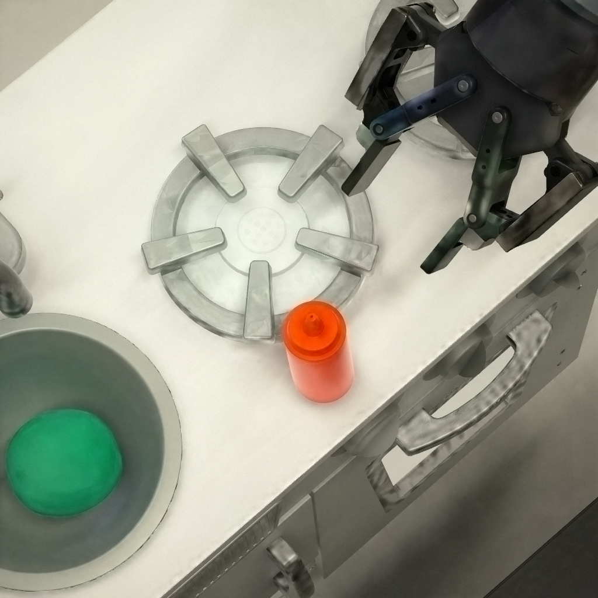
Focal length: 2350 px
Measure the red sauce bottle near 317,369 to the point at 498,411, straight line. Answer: roughly 0.42 m
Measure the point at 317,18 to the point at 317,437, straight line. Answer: roughly 0.26 m
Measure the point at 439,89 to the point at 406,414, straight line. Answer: roughly 0.30 m
